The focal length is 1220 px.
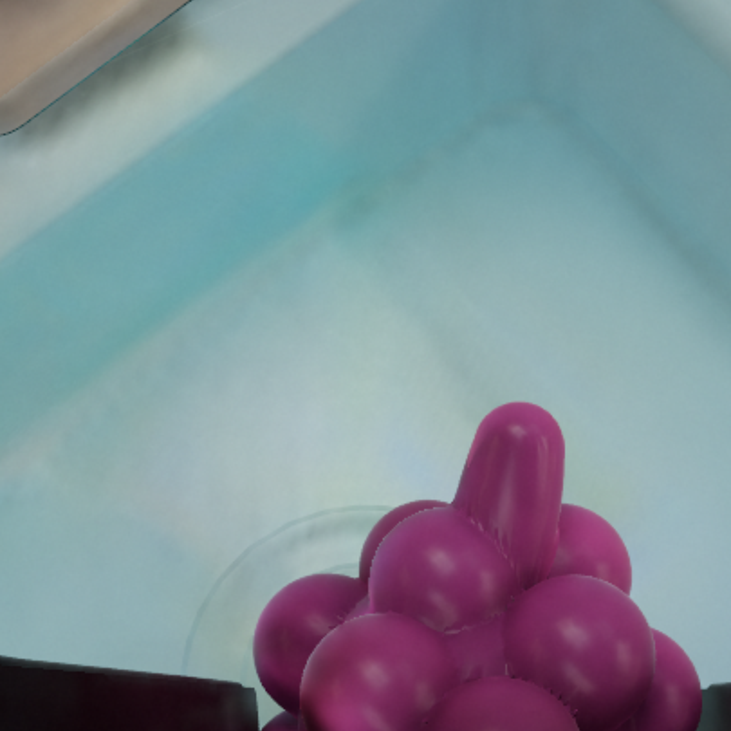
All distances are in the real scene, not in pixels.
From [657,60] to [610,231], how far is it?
0.044 m

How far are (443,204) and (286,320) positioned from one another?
3.9cm

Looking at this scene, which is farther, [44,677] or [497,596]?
[497,596]

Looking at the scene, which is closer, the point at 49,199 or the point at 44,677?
the point at 44,677

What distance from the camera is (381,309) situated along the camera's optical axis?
0.243 meters

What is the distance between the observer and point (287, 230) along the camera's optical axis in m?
0.240

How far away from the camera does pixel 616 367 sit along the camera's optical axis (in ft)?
0.768

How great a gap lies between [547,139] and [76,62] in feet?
0.324

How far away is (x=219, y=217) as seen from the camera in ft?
0.725

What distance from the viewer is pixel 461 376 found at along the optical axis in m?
0.238

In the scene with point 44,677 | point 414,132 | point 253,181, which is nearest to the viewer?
point 44,677

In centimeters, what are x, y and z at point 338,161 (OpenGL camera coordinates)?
(-0.5, 3.8, -23.1)

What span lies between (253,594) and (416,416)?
4.6 cm

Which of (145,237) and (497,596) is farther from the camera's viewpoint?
(145,237)

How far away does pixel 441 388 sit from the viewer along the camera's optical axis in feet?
0.779

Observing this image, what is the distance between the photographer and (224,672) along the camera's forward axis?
230mm

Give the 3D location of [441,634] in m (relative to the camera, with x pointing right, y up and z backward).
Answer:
(0.006, -0.021, -0.093)

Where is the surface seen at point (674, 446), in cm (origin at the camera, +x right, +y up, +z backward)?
(5.9, -1.5, -22.9)

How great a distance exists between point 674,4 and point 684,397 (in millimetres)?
76

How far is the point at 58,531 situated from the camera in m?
0.239

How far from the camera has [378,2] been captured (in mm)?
200

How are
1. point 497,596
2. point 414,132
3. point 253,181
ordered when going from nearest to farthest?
point 497,596, point 253,181, point 414,132

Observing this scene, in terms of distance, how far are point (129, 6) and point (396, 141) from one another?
65 mm
